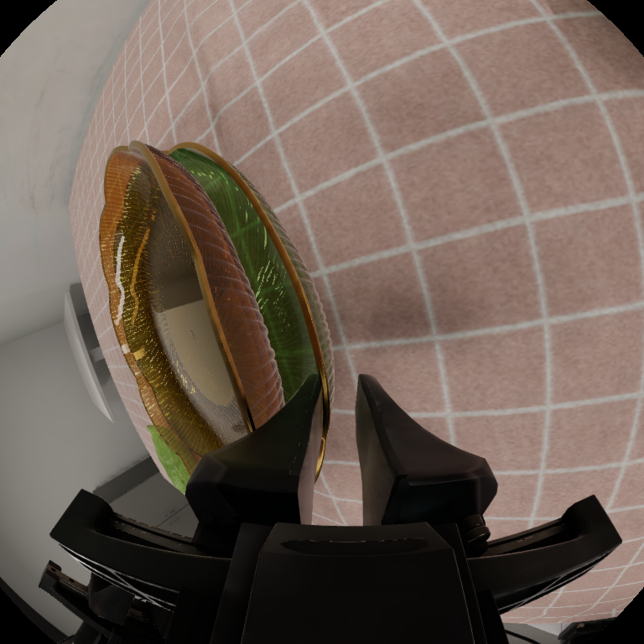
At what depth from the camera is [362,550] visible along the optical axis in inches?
0.93

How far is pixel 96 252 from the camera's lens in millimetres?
376

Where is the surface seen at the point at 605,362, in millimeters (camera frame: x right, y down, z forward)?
(113, 16, 74)

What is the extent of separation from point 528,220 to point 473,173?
2.7cm

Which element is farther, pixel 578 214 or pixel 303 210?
pixel 303 210

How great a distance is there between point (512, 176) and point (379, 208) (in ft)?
0.186

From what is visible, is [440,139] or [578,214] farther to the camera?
[440,139]

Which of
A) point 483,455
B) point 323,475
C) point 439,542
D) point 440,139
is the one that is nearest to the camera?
point 439,542

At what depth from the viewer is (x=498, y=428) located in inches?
4.32

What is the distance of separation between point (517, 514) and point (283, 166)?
9.05 inches

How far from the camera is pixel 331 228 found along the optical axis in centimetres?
12.9

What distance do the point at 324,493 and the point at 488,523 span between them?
0.121m

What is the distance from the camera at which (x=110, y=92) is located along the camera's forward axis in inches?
9.21

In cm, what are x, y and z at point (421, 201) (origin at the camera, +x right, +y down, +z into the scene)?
(3.9, -4.7, 10.2)

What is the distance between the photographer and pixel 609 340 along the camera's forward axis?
0.235 feet

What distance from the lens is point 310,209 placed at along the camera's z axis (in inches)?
5.17

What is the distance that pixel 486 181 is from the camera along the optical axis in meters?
0.085
